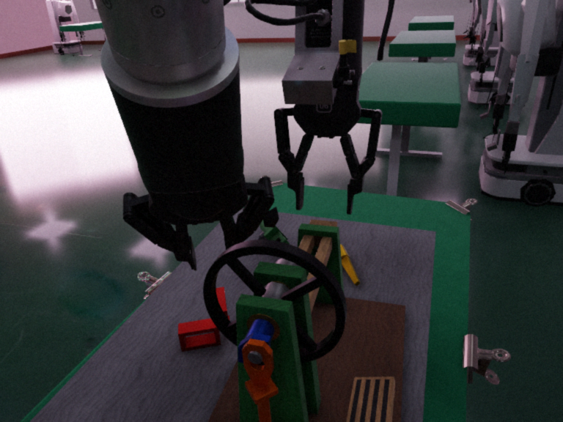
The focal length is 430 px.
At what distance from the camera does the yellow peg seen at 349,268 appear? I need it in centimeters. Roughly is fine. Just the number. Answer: 62
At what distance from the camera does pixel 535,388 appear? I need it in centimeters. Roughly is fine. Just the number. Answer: 141
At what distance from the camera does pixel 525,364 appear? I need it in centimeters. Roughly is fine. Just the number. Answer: 150
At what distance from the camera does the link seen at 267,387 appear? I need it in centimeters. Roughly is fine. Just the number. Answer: 30
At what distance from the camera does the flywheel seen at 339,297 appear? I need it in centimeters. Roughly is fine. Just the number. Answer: 31
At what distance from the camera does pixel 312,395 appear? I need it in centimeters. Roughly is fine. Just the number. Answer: 40
